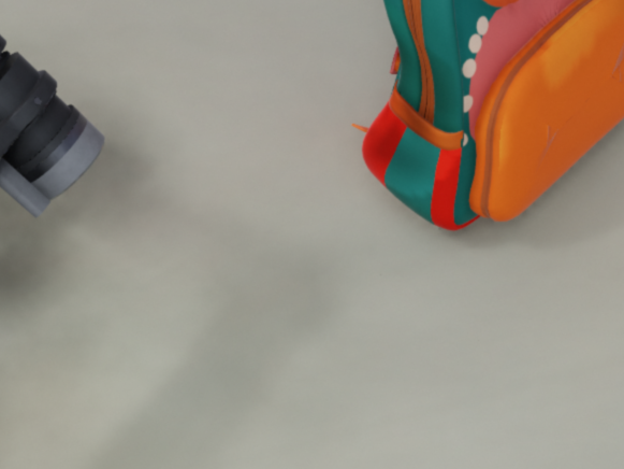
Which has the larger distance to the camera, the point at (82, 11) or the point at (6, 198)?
The point at (82, 11)
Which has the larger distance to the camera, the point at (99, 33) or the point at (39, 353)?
The point at (99, 33)
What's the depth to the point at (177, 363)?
Around 888 mm
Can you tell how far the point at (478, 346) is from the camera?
Around 881 mm
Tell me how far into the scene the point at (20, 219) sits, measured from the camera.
Around 989 mm
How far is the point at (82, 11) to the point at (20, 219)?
Around 257 mm
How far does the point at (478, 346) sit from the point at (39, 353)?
Around 303 mm
